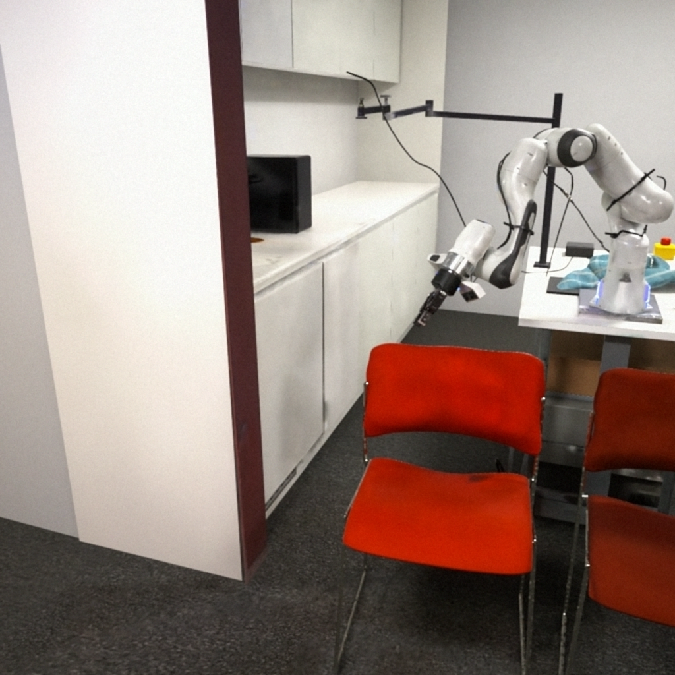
Is it the case that the point at (94, 131) is closer to the camera than the point at (475, 566)? Answer yes or no.
no

Is it the case that the red chair @ (442, 530) lies farther from the camera than the point at (470, 242)? Answer yes or no.
no

What's the distance to the point at (58, 392) from the camera position? Tell me briefly.
202 cm, roughly.

Between the point at (543, 598) and the point at (459, 523), which is nearer the lens? Tell me briefly.
Should be the point at (459, 523).

In this picture, how far from the camera is the point at (401, 402)? Tell me briefly.
Somewhere near 180 cm.

